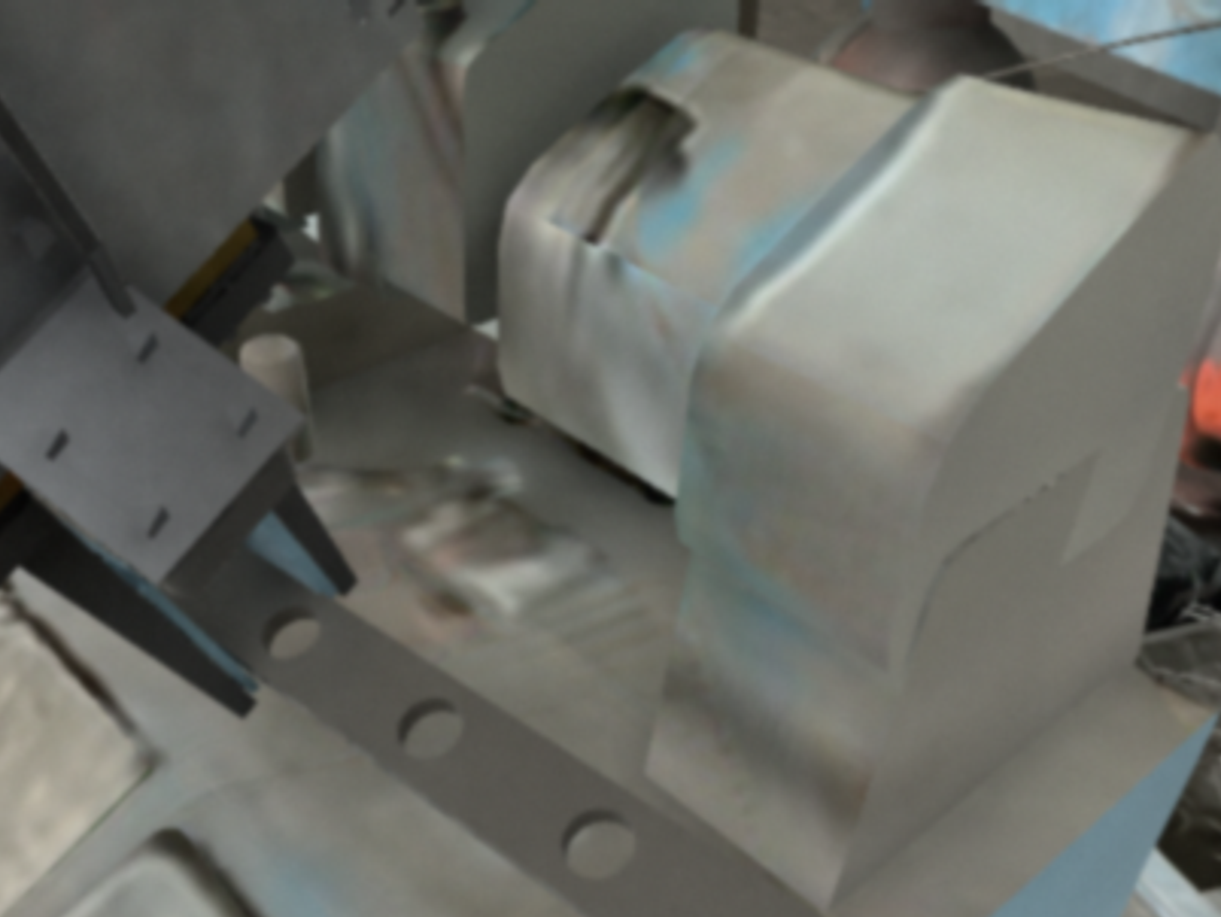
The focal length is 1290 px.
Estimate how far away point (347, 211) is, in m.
0.264
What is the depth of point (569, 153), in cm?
23.0
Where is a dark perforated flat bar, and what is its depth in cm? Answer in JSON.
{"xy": [694, 915], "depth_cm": 18.5}
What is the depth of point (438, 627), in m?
0.291
